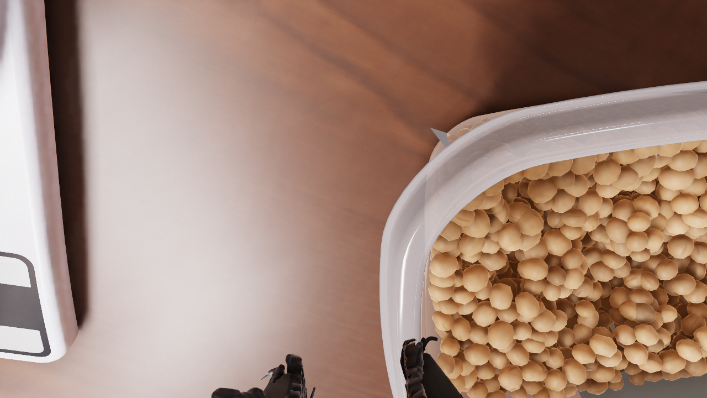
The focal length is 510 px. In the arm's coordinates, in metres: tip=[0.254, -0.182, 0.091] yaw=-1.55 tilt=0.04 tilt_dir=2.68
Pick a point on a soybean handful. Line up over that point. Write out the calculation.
Soybean handful: at (466, 304)
Going straight down, the gripper lands at: (352, 173)
Gap right in the image ~ 0.035 m
Gap up in the image ~ -0.023 m
Image right, in the arm's axes = (cos(yaw), sin(yaw)) = (cos(-1.55), sin(-1.55)) = (0.021, -1.000)
Image up, in the arm's axes = (-sin(yaw), cos(yaw)) = (1.000, 0.021)
Move = gap right * image right + gap up * image up = 0.035 * (0.021, -1.000) + (-0.023) * (1.000, 0.021) = (-0.022, -0.035) m
Target = tip + move = (0.254, -0.182) + (-0.022, -0.035) = (0.232, -0.217) m
Length of the move = sqrt((-0.022)**2 + (-0.035)**2) = 0.041 m
Lined up before the move (within 0.02 m)? 0.041 >= 0.02, so no
